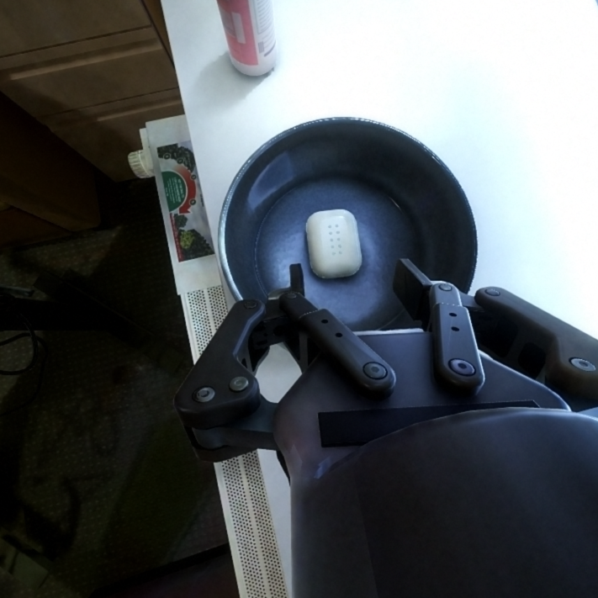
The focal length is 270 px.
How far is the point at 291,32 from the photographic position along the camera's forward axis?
11.16 inches

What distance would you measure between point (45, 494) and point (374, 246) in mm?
1422

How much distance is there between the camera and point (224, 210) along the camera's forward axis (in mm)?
192

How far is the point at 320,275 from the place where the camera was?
0.231 m

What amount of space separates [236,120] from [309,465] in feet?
1.020

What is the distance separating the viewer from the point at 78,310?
80.8 centimetres

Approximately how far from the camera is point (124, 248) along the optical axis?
1057 millimetres

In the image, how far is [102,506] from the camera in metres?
0.947

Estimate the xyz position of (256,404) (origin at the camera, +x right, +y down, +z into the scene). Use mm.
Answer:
(-13, 31, 79)

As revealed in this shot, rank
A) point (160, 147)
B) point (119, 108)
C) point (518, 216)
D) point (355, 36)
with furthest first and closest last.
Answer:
point (119, 108)
point (160, 147)
point (355, 36)
point (518, 216)

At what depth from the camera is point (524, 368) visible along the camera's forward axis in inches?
4.11

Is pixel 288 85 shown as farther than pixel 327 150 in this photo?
Yes

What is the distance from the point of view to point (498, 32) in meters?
0.284

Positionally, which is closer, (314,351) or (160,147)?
(314,351)

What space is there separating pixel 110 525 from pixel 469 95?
147.6cm

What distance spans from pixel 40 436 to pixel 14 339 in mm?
827

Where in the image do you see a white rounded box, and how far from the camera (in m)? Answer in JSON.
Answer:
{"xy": [337, 234], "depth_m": 0.227}

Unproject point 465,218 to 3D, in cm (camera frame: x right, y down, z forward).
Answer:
(12.0, -5.8, 19.1)
